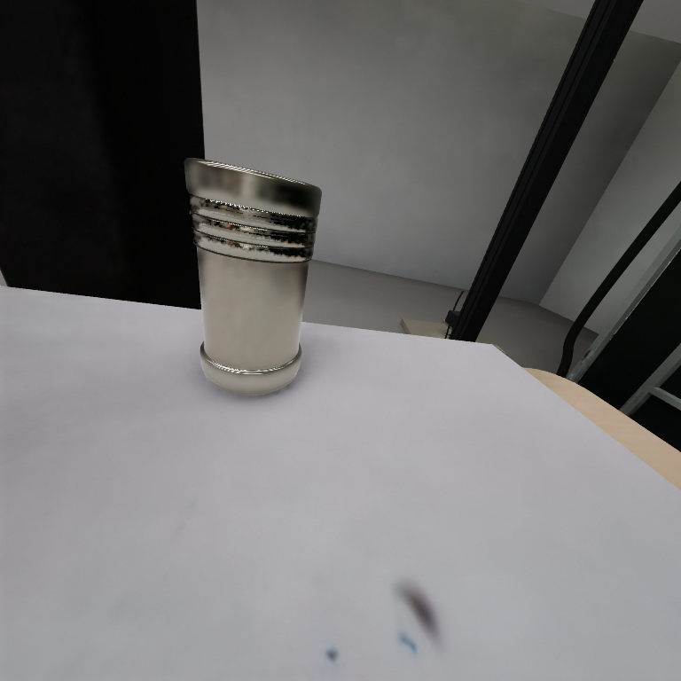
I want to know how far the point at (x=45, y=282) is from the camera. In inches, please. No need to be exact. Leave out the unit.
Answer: 9
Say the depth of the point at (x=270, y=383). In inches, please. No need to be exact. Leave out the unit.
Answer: 4
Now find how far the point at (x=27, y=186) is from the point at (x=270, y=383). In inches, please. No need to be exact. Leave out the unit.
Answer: 11
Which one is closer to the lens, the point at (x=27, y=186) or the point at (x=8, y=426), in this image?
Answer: point at (x=8, y=426)
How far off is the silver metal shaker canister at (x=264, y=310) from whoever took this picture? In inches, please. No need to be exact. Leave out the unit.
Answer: 3
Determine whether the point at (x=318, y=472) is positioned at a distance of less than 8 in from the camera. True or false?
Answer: True
